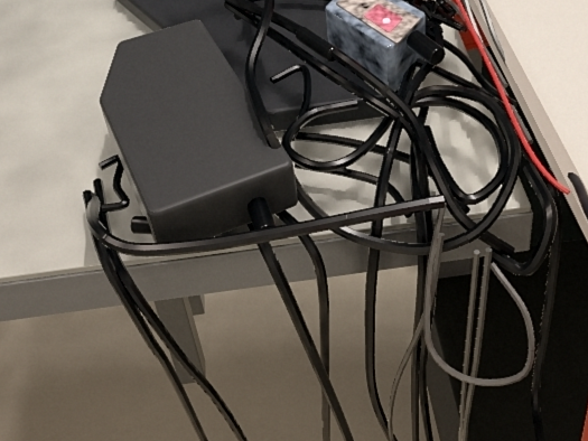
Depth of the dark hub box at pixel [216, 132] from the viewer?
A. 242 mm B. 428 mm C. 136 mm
B. 428 mm
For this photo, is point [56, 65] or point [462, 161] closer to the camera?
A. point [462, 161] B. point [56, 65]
A. point [462, 161]
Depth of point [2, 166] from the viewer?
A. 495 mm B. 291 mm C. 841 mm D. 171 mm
A. 495 mm
